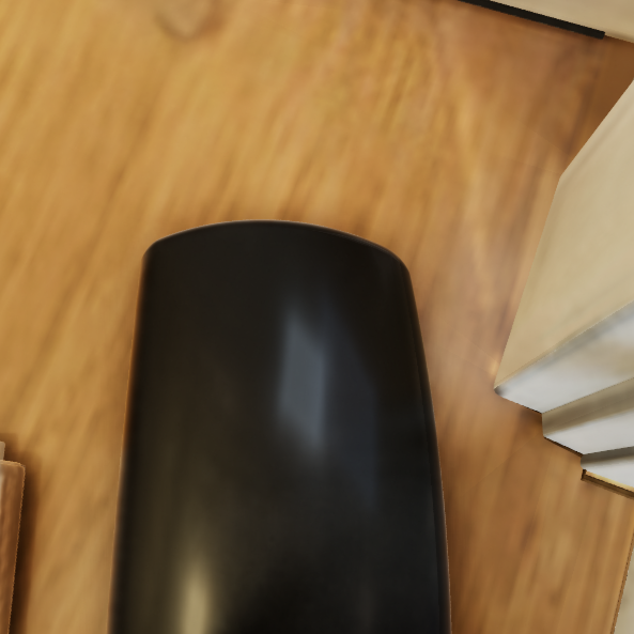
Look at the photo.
Prompt: Are the camera and pixel (374,283) separated by more than 10 cm?
Response: yep

Prompt: Estimate the distance from the camera to pixel (278,442). Give it in centimetres. Leave out the unit.
Response: 11.7

Prompt: I'd like to know which is nearer the camera: pixel (122,50) or pixel (427,510).
Response: pixel (427,510)

Prompt: Find the depth of pixel (624,436). Give it in centimetres. Leave out the unit.
Response: 12.0

Prompt: what is distance of pixel (397,24) to the camera
Give it in centimetres. Leave out the unit.
Response: 17.5

